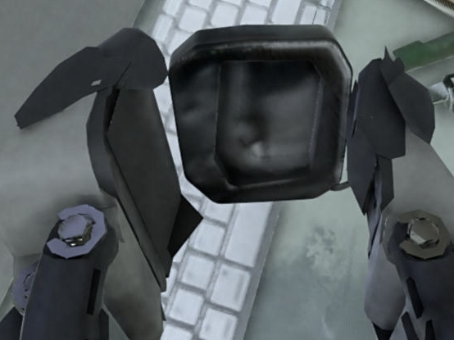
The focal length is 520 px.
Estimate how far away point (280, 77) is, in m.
0.12
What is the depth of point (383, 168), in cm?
10.2
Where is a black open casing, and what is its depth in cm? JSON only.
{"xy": [267, 129], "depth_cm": 13.1}
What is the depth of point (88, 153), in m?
0.08
